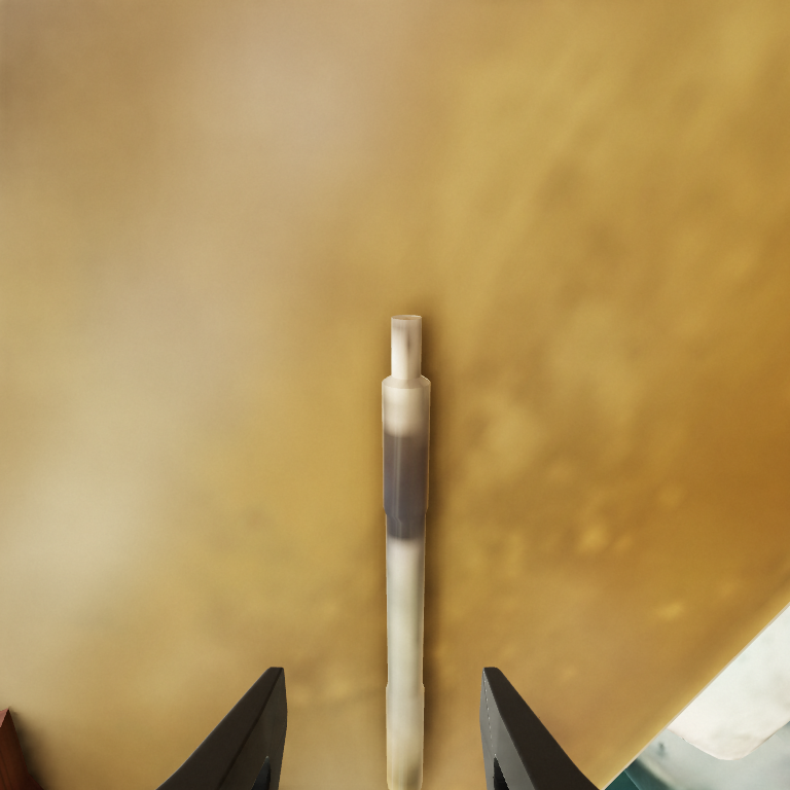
1. Is the pointing axis of your fingers within 22 millimeters of the pen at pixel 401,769?
no
2. remaining TCP advance to the pen?
16 millimeters
3. Is pixel 585,145 at a distance of less than 70 millimeters from the tips of the gripper fingers?
no
4. To aim at pixel 236,62, must I shift up or down in what my camera sees?
up
5. Calculate the end-effector-frame translation, excluding approach, that aligns the gripper with pixel 86,581.
left by 74 millimeters and up by 5 millimeters
